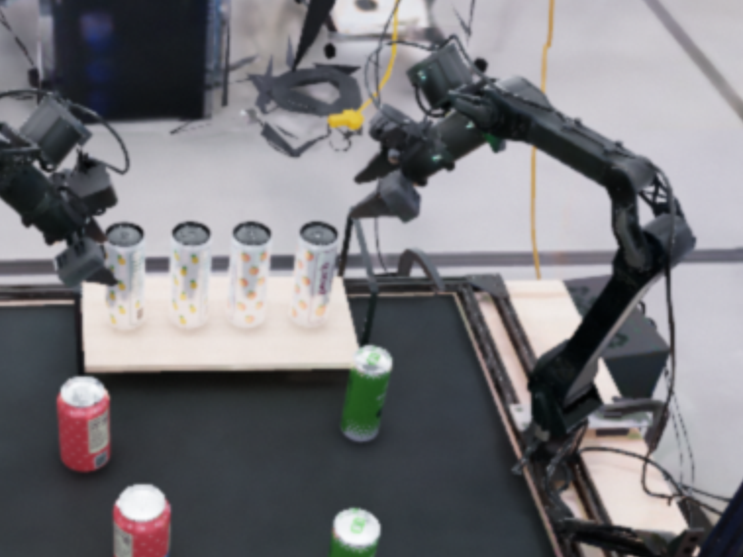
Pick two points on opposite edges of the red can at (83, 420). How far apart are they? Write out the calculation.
Actual size ≈ 12.5 cm
Endpoints: (83, 377), (83, 470)
Apparent size = 470 - 377 = 93 px
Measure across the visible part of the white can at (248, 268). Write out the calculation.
Actual size ≈ 15.7 cm
Endpoints: (243, 327), (253, 222)
Apparent size = sqrt((253 - 243)^2 + (327 - 222)^2) = 105 px
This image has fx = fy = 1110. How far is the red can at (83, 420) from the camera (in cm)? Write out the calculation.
Depth = focal length * actual size / apparent size = 1110 * 12.5 / 93 = 149.2 cm
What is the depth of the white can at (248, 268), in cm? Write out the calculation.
Depth = focal length * actual size / apparent size = 1110 * 15.7 / 105 = 166.0 cm
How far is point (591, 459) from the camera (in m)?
1.548
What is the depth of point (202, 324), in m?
1.639
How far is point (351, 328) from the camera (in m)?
1.652
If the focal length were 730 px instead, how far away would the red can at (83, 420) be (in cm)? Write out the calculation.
Depth = focal length * actual size / apparent size = 730 * 12.5 / 93 = 98.1 cm
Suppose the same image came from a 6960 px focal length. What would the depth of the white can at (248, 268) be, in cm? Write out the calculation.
Depth = focal length * actual size / apparent size = 6960 * 15.7 / 105 = 1040.7 cm
